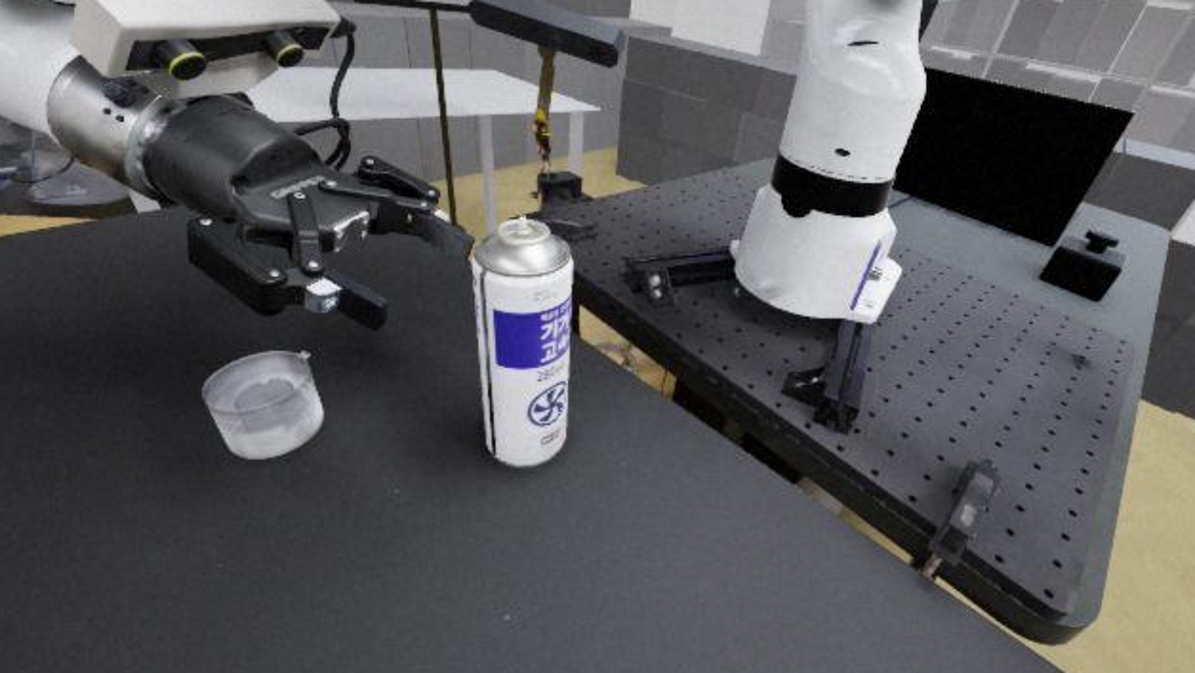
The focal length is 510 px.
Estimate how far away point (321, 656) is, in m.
0.263
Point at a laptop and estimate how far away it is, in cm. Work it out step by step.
Position in the image: (961, 147)
Edges: (992, 224), (1028, 89)
Size in the image = sqrt((1028 - 992)^2 + (224 - 89)^2) = 140 px
True size ≈ 23.9 cm
Depth = focal length * true size / size in the image = 510 * 23.9 / 140 = 87.1 cm
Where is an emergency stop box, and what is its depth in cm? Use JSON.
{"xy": [1077, 264], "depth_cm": 72.6}
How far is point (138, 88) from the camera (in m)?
0.284
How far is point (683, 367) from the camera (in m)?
0.497
